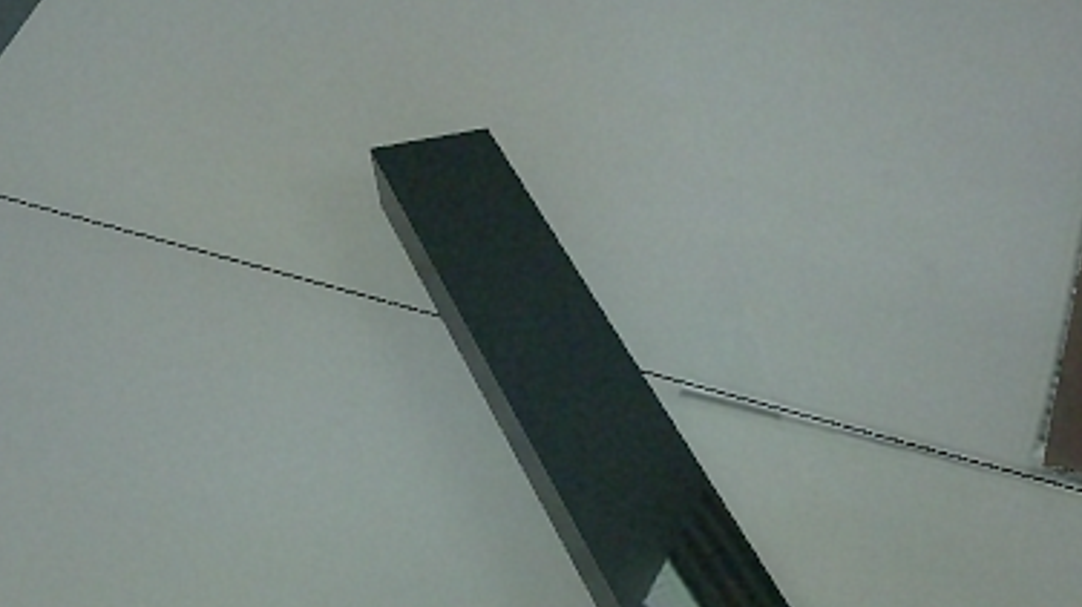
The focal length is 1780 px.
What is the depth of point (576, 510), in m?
0.615
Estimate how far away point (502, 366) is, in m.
0.653
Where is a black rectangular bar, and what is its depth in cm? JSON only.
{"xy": [493, 237], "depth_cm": 68.9}
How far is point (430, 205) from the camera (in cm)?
70.1
